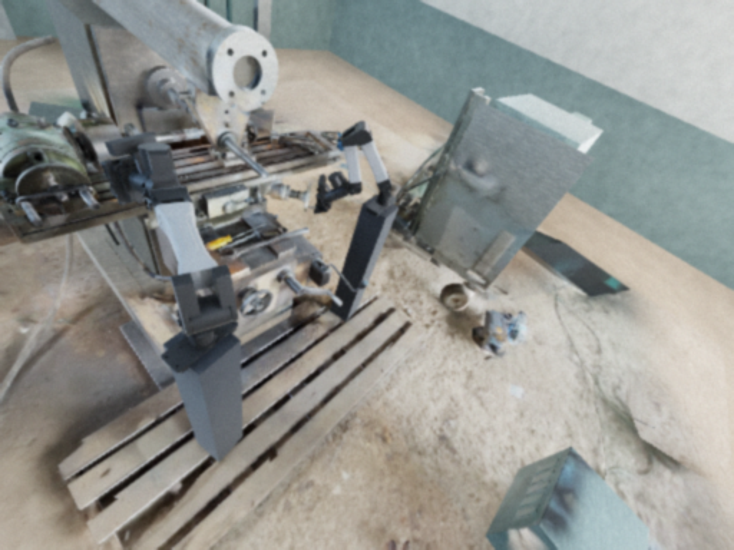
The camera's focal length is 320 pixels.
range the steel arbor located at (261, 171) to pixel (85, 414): 1.5 m.
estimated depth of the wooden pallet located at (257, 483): 1.5 m.
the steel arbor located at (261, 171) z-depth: 1.0 m.
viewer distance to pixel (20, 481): 1.3 m.
